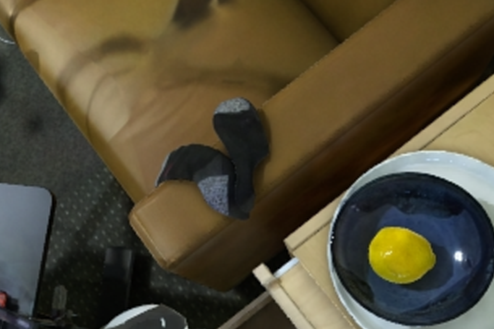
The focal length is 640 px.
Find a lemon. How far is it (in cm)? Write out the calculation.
Location: (394, 253)
Edge pixels: (369, 255), (435, 255)
Size in pixels = 435 - 369 = 66 px
Physical size ≈ 7.7 cm
Depth = focal length * physical size / size in pixels = 640 * 7.7 / 66 = 74.7 cm
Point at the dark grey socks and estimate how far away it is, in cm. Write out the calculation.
Location: (235, 114)
Edge pixels: (204, 195), (242, 98)
Size in pixels = sqrt((242 - 204)^2 + (195 - 98)^2) = 104 px
Physical size ≈ 15.4 cm
Depth = focal length * physical size / size in pixels = 640 * 15.4 / 104 = 94.8 cm
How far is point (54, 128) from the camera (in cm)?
180.0
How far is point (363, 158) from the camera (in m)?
1.20
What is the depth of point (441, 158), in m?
0.83
